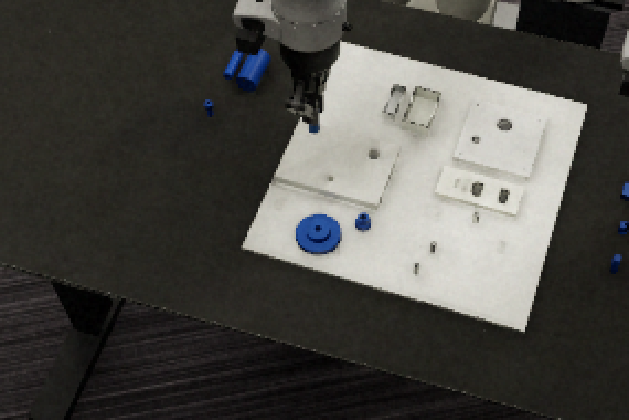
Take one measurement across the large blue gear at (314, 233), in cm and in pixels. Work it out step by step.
Real span ≈ 6.0 cm
Opposite edges: (296, 233), (341, 233)
Span in pixels = 341 - 296 = 45 px
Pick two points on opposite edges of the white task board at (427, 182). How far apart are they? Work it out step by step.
Real span ≈ 38.0 cm
Opposite edges: (289, 142), (555, 219)
Span in pixels = sqrt((555 - 289)^2 + (219 - 142)^2) = 277 px
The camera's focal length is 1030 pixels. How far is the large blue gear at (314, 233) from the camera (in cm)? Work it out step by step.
Distance = focal length * real span / span in pixels = 1030 * 6.0 / 45 = 137.3 cm
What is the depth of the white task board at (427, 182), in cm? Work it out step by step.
Distance = focal length * real span / span in pixels = 1030 * 38.0 / 277 = 141.3 cm
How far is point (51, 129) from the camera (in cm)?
146.7
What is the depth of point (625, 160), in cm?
144.1
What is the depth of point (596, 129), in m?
1.469
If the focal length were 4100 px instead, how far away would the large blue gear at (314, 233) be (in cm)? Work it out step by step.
Distance = focal length * real span / span in pixels = 4100 * 6.0 / 45 = 546.7 cm
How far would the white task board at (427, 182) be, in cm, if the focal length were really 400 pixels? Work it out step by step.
Distance = focal length * real span / span in pixels = 400 * 38.0 / 277 = 54.9 cm
